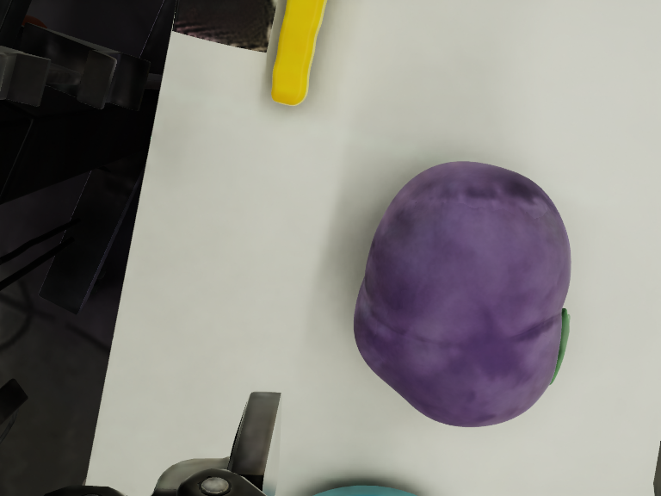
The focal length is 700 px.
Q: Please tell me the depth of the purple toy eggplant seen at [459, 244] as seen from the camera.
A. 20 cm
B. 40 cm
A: A. 20 cm
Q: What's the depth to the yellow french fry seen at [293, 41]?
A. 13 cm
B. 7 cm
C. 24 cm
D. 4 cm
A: C. 24 cm
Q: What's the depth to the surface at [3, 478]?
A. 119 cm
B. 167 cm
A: A. 119 cm
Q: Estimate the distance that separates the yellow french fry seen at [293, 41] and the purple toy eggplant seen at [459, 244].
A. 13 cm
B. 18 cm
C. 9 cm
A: C. 9 cm
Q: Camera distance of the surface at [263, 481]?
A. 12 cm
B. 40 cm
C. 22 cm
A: A. 12 cm
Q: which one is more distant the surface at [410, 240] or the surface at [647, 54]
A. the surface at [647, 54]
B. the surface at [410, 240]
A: A. the surface at [647, 54]
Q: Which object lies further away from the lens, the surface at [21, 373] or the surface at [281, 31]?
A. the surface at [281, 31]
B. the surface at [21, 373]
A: B. the surface at [21, 373]
